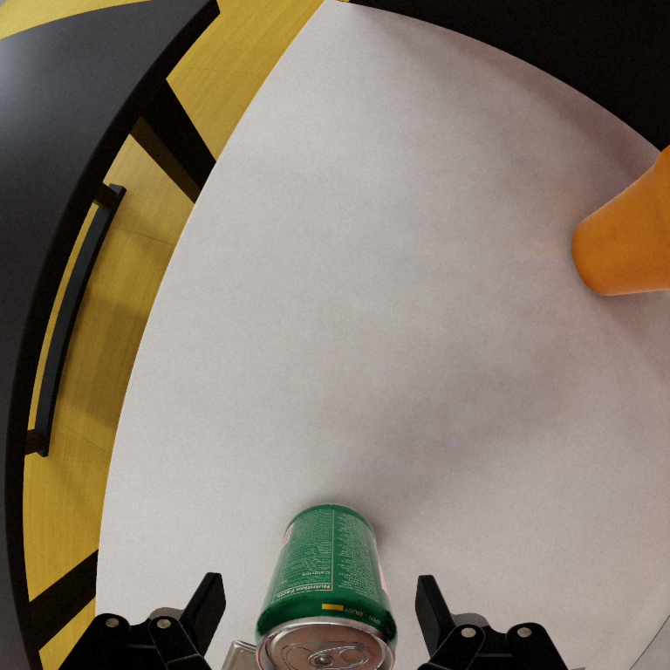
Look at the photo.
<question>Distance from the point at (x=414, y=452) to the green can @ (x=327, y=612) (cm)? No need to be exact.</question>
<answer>11 cm</answer>
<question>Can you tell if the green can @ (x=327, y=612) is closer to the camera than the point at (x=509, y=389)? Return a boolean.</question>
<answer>true</answer>
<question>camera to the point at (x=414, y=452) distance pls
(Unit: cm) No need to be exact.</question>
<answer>19 cm</answer>
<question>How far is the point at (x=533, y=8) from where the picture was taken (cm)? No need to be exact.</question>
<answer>15 cm</answer>
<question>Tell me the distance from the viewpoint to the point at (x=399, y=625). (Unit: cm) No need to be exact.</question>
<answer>18 cm</answer>
